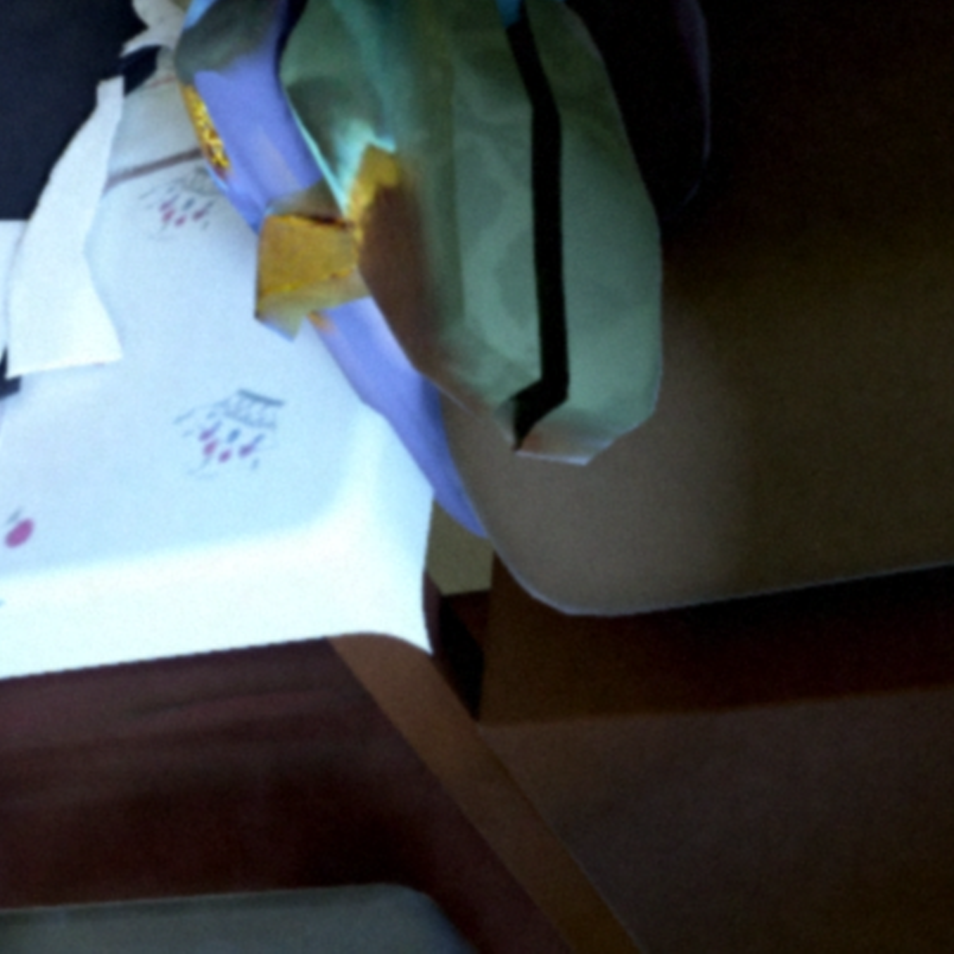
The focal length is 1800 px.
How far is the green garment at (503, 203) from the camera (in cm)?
64.8
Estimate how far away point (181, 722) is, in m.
1.760
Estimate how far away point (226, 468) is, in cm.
82.2
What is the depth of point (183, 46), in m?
0.680
